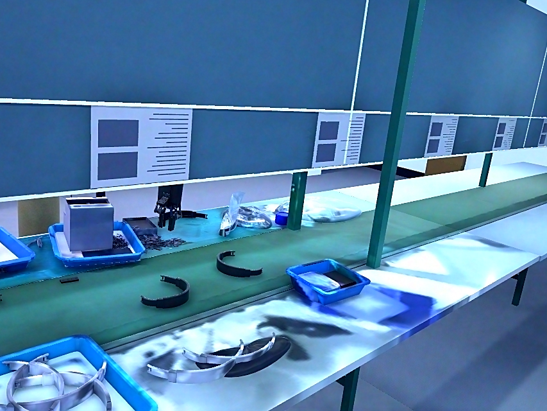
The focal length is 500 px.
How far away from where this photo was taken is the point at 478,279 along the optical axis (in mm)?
1845

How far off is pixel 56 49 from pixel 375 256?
1.238m

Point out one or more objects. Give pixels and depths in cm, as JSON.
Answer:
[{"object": "black headband", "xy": [224, 267], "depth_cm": 167.1}, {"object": "blue tray", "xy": [120, 228], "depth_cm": 195.1}]

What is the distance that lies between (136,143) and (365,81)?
1.011 m

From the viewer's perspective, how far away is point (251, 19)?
149.2 centimetres

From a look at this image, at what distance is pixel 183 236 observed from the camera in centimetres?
197.8

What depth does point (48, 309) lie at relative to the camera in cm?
134.6

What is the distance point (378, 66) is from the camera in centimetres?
198.9

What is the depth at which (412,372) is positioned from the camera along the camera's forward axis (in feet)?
8.582

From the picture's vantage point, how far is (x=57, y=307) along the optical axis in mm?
1360

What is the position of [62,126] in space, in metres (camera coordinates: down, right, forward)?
(-0.186, -0.498, 1.194)

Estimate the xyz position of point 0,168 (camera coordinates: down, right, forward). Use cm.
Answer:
(-8.2, -60.4, 112.7)

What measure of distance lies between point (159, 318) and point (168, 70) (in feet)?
2.189

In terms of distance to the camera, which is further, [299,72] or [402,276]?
[402,276]

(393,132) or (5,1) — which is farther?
(393,132)

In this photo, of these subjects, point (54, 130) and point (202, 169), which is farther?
point (202, 169)

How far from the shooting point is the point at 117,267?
1641mm

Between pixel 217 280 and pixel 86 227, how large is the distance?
1.585 ft
